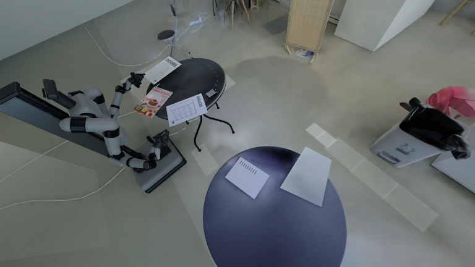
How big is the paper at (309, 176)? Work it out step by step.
Real size: about 26.9 cm
Opposite edges: (300, 197), (320, 154)
Size in pixels = sqrt((320 - 300)^2 + (197 - 154)^2) = 47 px
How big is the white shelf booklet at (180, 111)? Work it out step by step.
Real size: about 29.5 cm
Opposite edges: (168, 116), (204, 102)
Size in pixels = sqrt((204 - 168)^2 + (116 - 102)^2) = 39 px
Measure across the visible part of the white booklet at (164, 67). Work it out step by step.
Real size: about 29.9 cm
Opposite edges: (148, 79), (175, 60)
Size in pixels = sqrt((175 - 148)^2 + (79 - 60)^2) = 33 px
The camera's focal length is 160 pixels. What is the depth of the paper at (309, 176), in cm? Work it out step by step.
Distance from the camera = focal length * real size / size in pixels = 160 * 26.9 / 47 = 91.6 cm
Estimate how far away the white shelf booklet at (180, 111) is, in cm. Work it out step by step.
Distance from the camera = focal length * real size / size in pixels = 160 * 29.5 / 39 = 121.0 cm
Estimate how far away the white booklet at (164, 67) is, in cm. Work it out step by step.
Distance from the camera = focal length * real size / size in pixels = 160 * 29.9 / 33 = 145.0 cm
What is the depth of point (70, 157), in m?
2.07
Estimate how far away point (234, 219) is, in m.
0.81
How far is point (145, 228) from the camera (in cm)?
152.3
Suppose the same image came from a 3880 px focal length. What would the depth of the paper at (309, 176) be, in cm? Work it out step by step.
Distance from the camera = focal length * real size / size in pixels = 3880 * 26.9 / 47 = 2220.7 cm
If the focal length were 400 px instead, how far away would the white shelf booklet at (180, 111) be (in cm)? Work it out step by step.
Distance from the camera = focal length * real size / size in pixels = 400 * 29.5 / 39 = 302.6 cm
